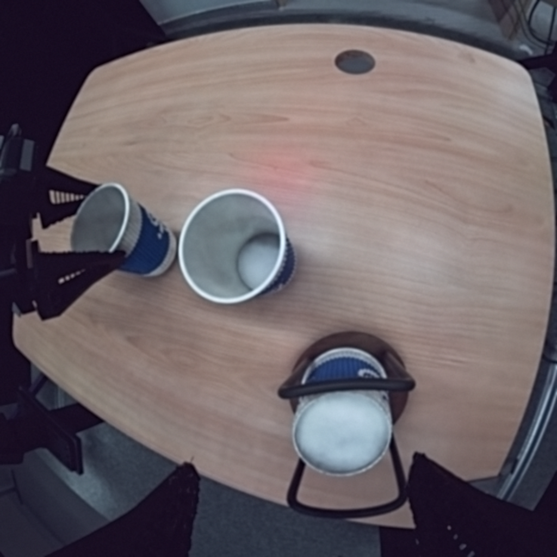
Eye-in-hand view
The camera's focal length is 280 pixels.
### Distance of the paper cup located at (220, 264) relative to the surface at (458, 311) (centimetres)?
21.7 cm

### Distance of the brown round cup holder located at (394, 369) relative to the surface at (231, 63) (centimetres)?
40.2 cm

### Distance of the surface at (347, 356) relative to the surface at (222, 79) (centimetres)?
36.0 cm

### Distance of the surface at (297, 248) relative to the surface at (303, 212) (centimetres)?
3.6 cm

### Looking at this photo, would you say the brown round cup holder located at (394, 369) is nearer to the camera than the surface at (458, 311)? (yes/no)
yes

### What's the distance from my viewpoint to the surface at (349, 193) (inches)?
10.0 in

